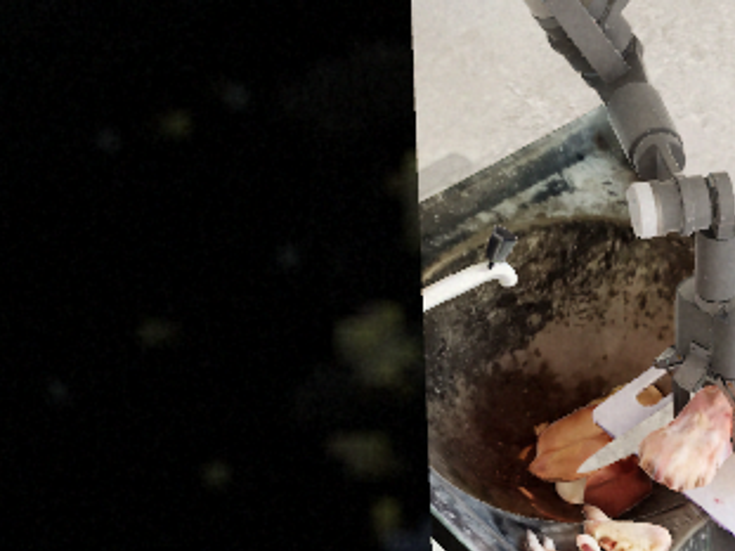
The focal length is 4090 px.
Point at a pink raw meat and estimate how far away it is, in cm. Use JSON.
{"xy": [674, 457], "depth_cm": 436.9}
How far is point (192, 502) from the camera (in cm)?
382.5
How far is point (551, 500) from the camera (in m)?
4.694
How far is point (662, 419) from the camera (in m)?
4.497
